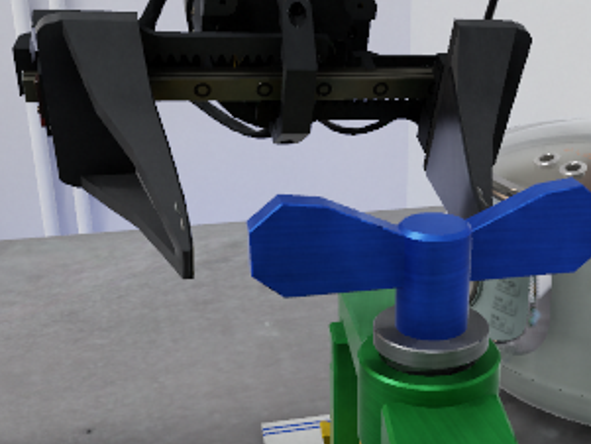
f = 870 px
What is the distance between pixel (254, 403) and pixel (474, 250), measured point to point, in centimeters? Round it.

39 centimeters.

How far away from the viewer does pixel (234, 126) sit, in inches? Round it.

14 inches.

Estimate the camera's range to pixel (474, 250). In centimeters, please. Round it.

17 centimeters.

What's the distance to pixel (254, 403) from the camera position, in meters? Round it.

0.54 meters.

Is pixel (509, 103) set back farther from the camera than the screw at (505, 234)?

Yep.

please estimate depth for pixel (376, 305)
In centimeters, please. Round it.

22 centimeters.

